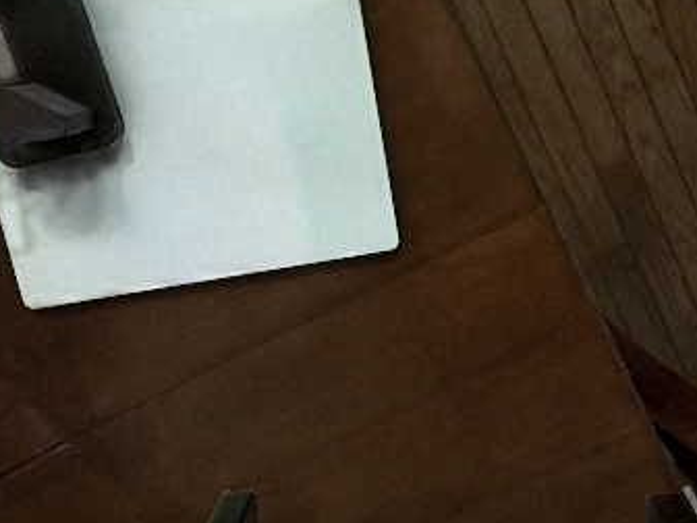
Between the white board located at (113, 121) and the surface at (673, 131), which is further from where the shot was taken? surface at (673, 131)
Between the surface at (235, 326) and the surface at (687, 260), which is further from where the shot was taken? surface at (687, 260)
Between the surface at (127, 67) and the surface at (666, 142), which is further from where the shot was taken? surface at (666, 142)
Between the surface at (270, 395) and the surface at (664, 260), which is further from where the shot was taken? surface at (664, 260)
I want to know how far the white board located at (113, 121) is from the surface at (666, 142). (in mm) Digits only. 968
